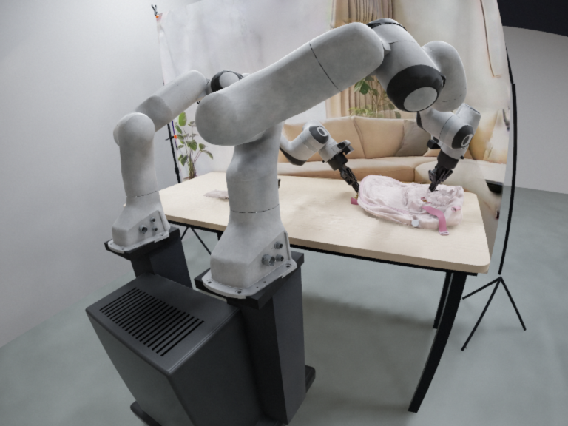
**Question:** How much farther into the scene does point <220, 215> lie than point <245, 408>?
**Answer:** 0.32m

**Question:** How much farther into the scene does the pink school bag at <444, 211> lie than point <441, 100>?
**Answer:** 0.28m

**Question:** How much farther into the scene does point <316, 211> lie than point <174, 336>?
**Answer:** 0.45m

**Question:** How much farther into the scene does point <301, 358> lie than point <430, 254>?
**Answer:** 0.14m

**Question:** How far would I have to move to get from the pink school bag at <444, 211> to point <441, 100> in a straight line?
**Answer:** 0.41m

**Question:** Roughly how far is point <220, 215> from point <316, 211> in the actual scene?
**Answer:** 0.35m

